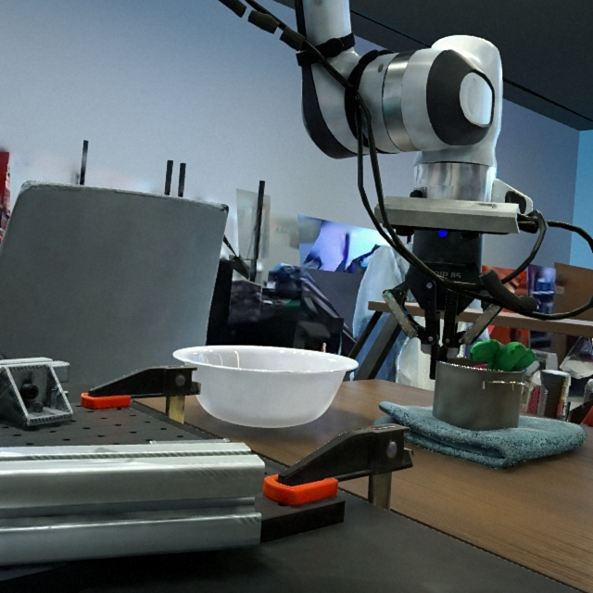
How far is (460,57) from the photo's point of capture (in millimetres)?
627

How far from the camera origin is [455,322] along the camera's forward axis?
732mm

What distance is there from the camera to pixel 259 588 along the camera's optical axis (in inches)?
11.97

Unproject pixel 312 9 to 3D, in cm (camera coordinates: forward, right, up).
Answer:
(64.8, 1.5, 27.0)

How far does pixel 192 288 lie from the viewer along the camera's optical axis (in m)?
1.394

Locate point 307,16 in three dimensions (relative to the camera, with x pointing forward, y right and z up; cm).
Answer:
(65.4, 1.0, 26.7)

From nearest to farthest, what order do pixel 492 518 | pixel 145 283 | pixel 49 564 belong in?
1. pixel 49 564
2. pixel 492 518
3. pixel 145 283

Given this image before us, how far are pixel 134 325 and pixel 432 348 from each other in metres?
0.752

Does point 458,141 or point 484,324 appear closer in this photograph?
point 458,141

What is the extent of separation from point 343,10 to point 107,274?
75.0 cm

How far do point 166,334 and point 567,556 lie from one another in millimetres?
1048

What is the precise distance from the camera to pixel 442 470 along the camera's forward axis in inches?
24.46

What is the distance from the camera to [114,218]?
3.988 ft

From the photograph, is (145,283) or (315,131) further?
(145,283)

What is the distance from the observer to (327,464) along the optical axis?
40.2 centimetres

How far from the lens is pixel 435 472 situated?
61.4 cm

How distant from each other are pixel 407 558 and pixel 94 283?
1018mm
